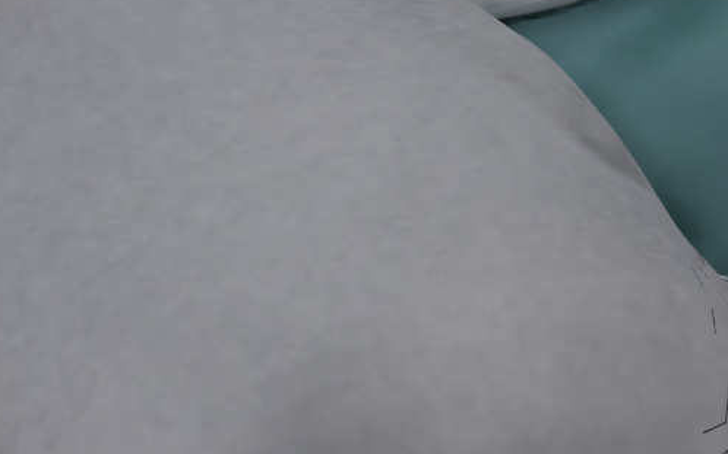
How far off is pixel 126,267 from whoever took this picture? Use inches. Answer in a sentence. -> The estimated depth of pixel 126,267 from the camera is 9.4in.
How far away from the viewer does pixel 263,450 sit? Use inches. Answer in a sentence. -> Pixel 263,450 lies at roughly 8.6in from the camera.
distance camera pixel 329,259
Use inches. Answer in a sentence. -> The range from the camera to pixel 329,259 is 9.3in.
